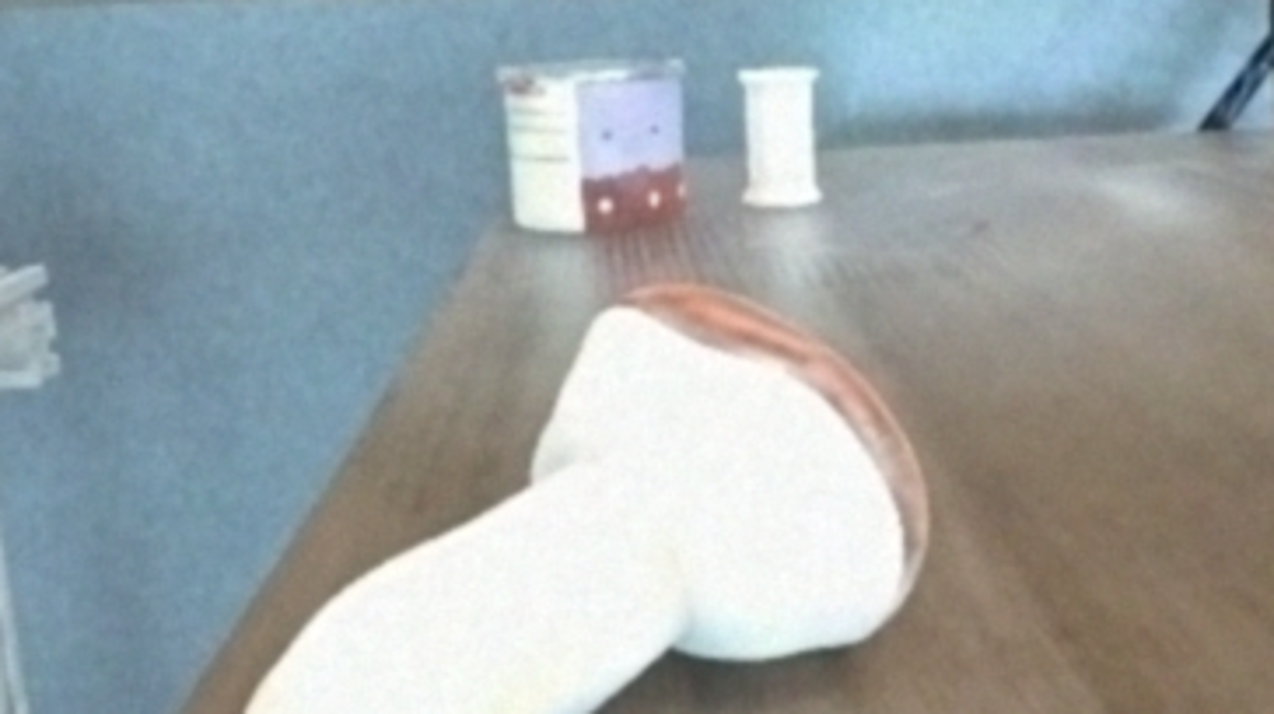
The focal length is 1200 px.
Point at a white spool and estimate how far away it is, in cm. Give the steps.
Position in the image: (785, 106)
Edge pixels: (778, 70), (782, 206)
Apparent span = sqrt((782 - 778)^2 + (206 - 70)^2) = 136 px
Real span ≈ 5.1 cm
Depth = focal length * real span / apparent span = 1200 * 5.1 / 136 = 45.0 cm
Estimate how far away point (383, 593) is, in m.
0.116
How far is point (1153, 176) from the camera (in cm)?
48.8
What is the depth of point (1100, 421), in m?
0.223
